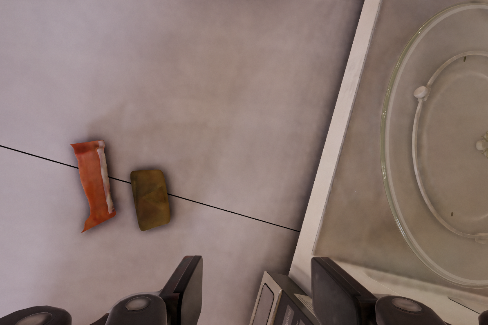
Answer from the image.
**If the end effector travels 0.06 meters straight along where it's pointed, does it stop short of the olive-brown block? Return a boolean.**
true

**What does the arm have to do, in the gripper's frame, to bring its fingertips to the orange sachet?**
0.156 meters to the left; 0.051 meters up; 0.138 meters forward

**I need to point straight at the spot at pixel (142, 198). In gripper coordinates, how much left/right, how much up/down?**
0.111 meters to the left; 0.022 meters up

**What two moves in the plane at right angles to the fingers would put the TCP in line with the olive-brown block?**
0.097 meters to the left; 0.029 meters up

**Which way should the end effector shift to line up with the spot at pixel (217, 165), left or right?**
left

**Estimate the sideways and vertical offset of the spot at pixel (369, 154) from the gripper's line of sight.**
0.151 meters to the right; 0.072 meters up

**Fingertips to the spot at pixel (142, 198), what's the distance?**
around 0.195 meters

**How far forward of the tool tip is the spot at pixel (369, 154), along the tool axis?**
around 0.182 meters

